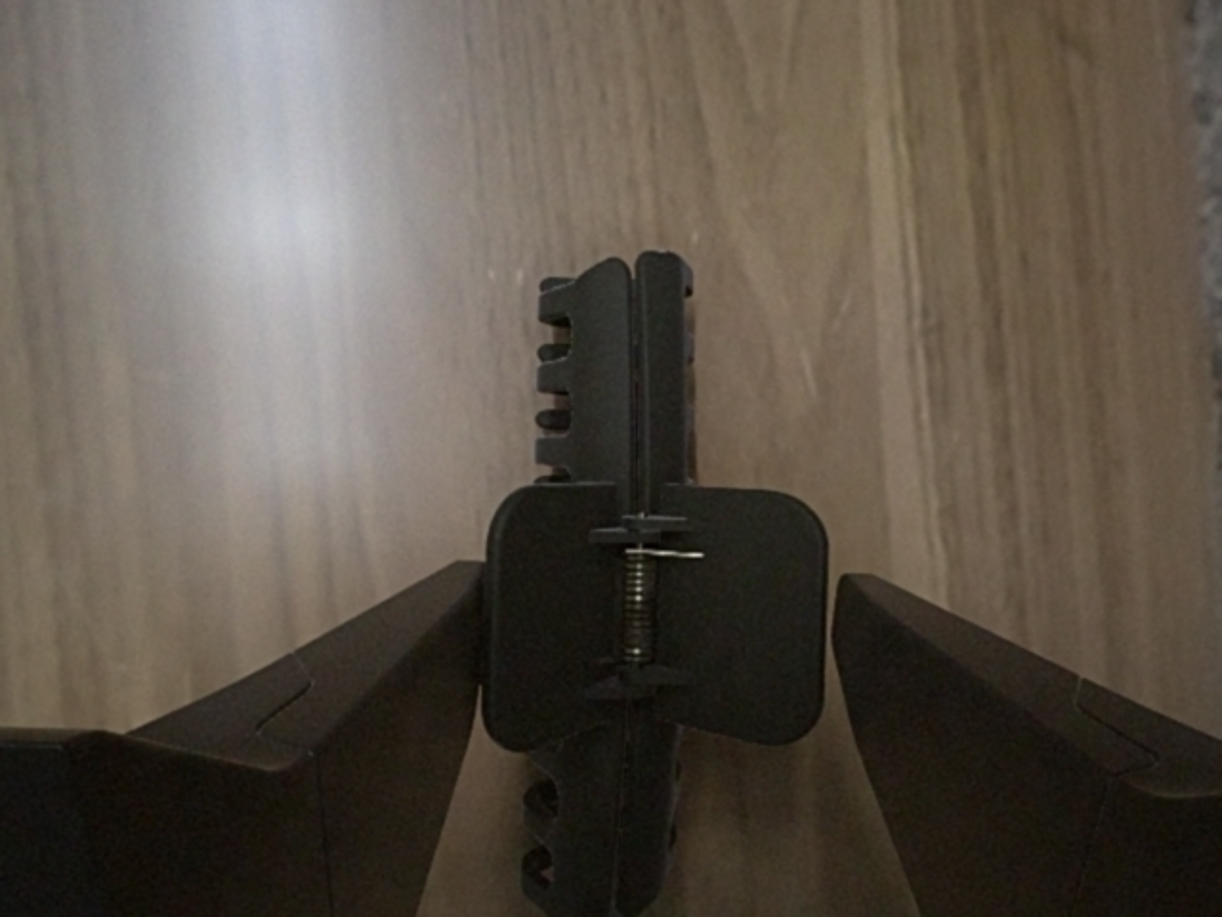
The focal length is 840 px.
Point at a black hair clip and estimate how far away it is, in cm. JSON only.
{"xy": [598, 614], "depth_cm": 11.7}
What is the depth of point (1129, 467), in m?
0.175
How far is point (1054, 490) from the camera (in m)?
0.173
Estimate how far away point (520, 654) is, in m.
0.104
